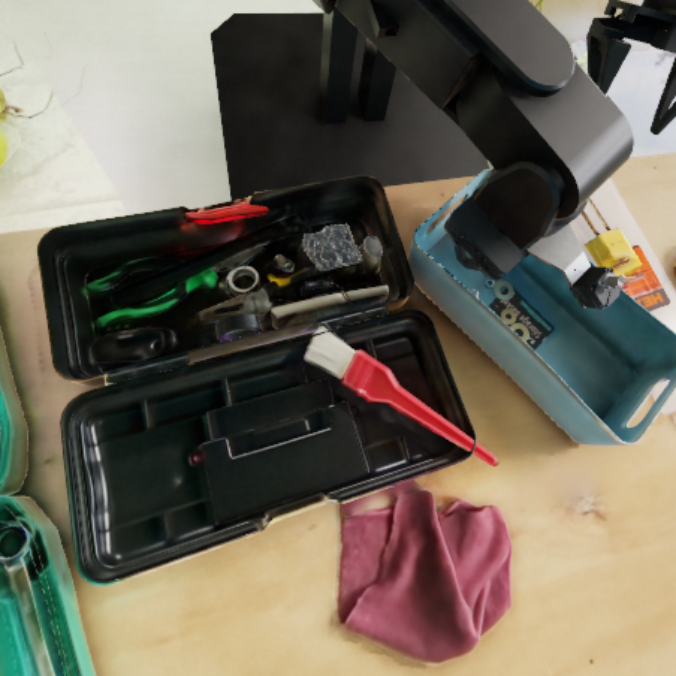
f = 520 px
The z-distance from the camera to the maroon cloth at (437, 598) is 44.9cm.
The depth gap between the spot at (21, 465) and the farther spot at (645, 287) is 9.8cm.
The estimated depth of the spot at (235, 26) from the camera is 126.1cm.
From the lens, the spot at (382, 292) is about 49.3cm away.
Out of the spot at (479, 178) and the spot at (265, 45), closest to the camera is the spot at (479, 178).
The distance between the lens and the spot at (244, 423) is 44.5cm.
